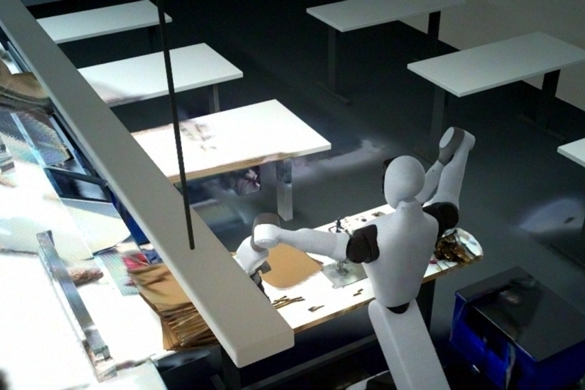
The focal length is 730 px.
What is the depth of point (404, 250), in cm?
272.6
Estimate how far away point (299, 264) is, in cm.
340.9
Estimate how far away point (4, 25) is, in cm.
218.8
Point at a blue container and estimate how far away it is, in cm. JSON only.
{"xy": [466, 335], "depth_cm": 378.9}
